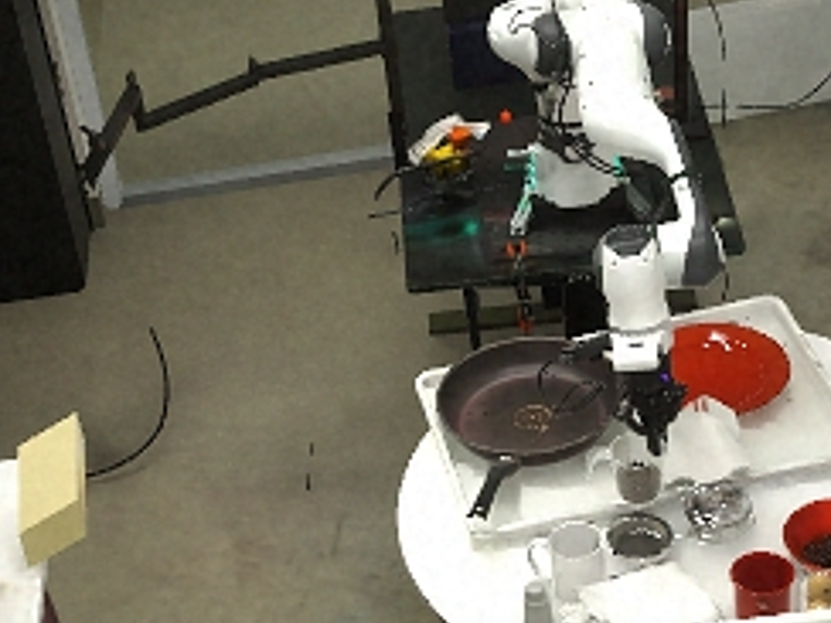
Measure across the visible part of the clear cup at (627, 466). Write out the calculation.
Real size ≈ 11.7 cm
Opposite edges: (586, 455), (663, 476)
Size in the image = √((663 - 586)² + (476 - 455)²) = 80 px
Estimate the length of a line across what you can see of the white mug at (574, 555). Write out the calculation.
Real size ≈ 10.5 cm
Opposite edges: (549, 578), (602, 532)
Size in the image = √((602 - 549)² + (578 - 532)²) = 70 px
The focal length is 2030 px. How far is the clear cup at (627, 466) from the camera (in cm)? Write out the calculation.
Distance = focal length × real size / size in the image = 2030 × 11.7 / 80 = 296.9 cm
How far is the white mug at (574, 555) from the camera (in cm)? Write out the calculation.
Distance = focal length × real size / size in the image = 2030 × 10.5 / 70 = 304.5 cm
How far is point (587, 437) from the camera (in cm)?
322.4
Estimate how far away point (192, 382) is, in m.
4.827
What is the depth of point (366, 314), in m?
4.929
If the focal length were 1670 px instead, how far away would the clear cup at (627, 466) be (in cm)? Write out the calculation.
Distance = focal length × real size / size in the image = 1670 × 11.7 / 80 = 244.2 cm
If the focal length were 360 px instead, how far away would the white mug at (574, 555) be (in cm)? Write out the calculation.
Distance = focal length × real size / size in the image = 360 × 10.5 / 70 = 54.0 cm
